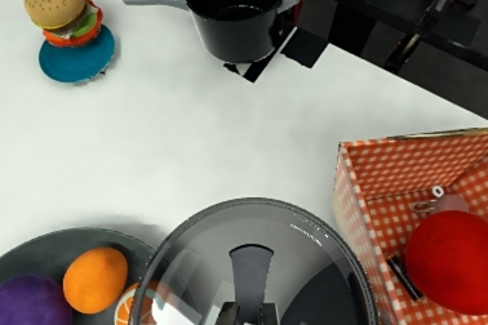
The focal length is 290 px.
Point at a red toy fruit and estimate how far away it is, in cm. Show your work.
Pixel: (448, 252)
Edge pixels: (443, 306), (486, 220)
Apparent size = sqrt((486 - 443)**2 + (306 - 220)**2) = 96 px
Real size ~ 7.3 cm
Distance = focal length * real size / apparent size = 290 * 7.3 / 96 = 22.1 cm
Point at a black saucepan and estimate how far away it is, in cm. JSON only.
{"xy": [230, 27], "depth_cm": 30.4}
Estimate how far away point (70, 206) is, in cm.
32.9
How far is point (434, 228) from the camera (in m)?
0.229
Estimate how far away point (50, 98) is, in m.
0.372
